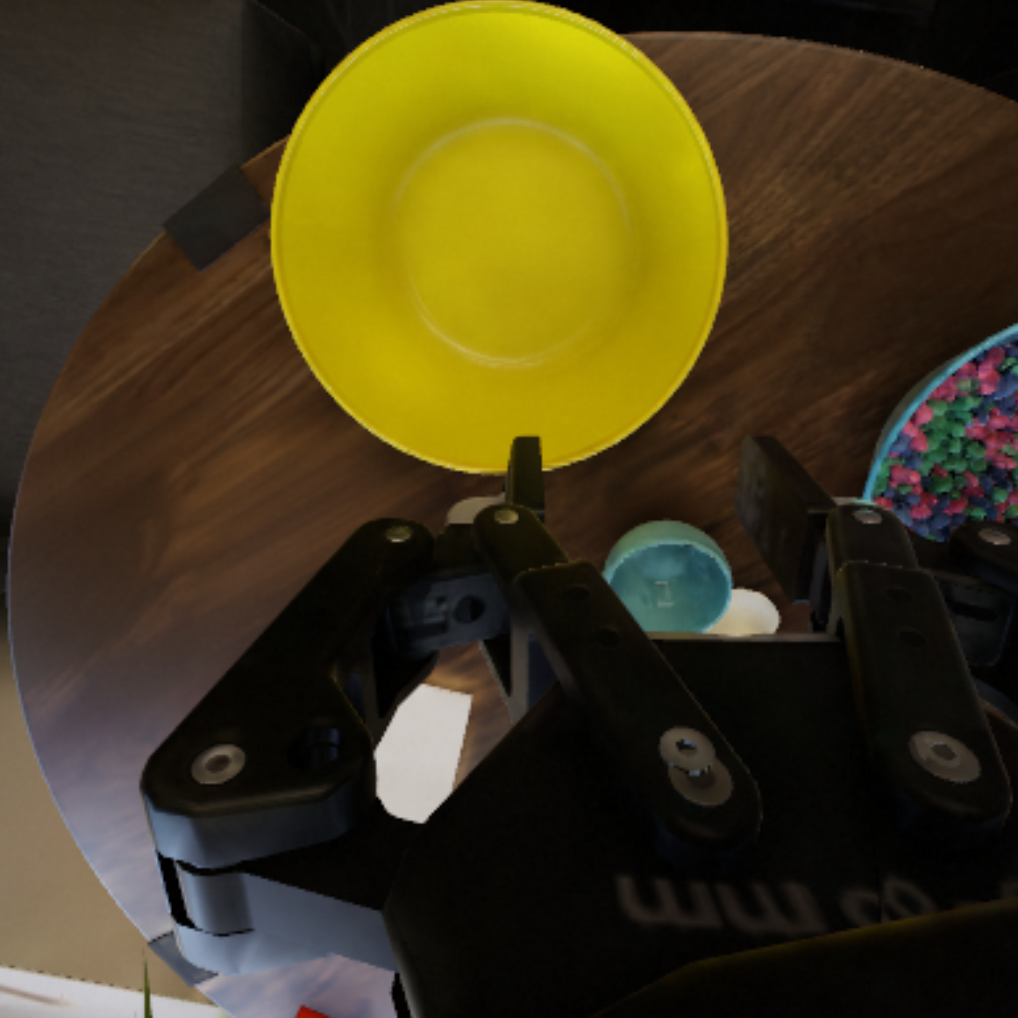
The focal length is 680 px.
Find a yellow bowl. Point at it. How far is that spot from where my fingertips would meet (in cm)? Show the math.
Where the fingertips would meet: pixel (638, 468), depth ≈ 16.7 cm
Yellow bowl: pixel (469, 290), depth ≈ 32.6 cm
Forward = object depth - fingertip depth = 32.6 - 16.7 = 15.9 cm
Right of the fingertips ≈ -5.1 cm
Down from the fingertips ≈ -7.5 cm
Total distance = √(forward² + right² + down²) = √(15.9² + (-5.1)² + (-7.5)²) = 18.3 cm
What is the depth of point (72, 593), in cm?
40.9
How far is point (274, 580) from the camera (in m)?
0.39
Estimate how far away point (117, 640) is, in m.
0.42
